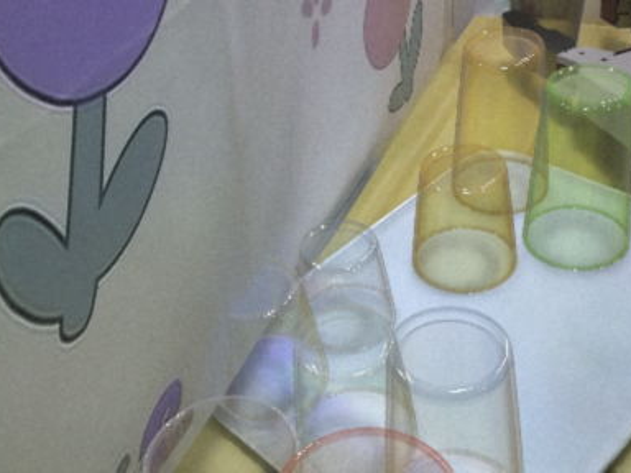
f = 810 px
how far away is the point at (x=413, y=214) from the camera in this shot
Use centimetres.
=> 70.6 centimeters
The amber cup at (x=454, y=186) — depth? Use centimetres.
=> 57.6 centimeters
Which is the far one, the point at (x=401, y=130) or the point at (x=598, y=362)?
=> the point at (x=401, y=130)
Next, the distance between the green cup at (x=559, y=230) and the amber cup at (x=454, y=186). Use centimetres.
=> 9.6 centimeters
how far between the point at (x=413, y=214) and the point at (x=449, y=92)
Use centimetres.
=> 22.0 centimeters
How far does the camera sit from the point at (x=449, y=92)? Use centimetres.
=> 87.0 centimeters
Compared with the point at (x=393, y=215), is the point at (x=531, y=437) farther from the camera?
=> no
